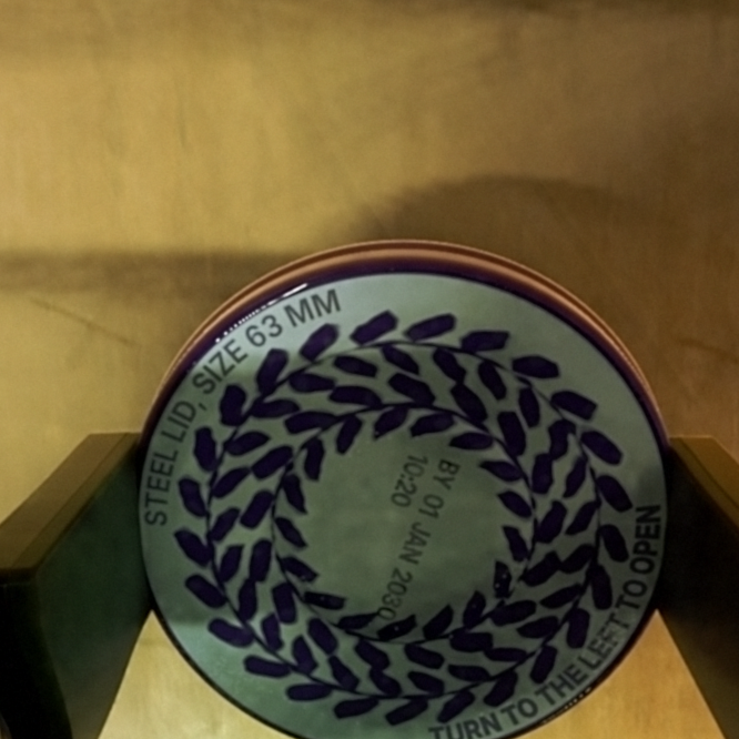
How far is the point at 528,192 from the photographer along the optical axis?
15.2cm

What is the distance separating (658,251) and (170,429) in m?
0.089

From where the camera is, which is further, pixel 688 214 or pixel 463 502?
pixel 688 214

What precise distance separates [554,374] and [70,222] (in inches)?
3.60

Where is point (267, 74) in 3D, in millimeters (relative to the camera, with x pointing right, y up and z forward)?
(-16, 47, 148)

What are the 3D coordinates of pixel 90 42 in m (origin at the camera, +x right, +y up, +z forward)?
(-0.044, 0.052, 0.148)

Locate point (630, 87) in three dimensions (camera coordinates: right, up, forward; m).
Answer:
(0.042, 0.045, 0.146)

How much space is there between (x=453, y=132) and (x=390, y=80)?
0.043 ft

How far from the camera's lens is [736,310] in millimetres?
155

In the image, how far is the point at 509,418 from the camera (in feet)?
0.349

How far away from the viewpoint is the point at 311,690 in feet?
0.384

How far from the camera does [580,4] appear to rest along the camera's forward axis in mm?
143

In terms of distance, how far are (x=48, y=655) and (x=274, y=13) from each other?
103 mm

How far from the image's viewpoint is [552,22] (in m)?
0.144

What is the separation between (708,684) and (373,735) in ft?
0.145

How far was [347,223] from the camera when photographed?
15.4 centimetres

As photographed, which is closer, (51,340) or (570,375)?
(570,375)

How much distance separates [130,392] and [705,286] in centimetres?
10.1

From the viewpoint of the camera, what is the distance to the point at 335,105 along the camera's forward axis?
149mm

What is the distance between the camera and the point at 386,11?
0.145 m
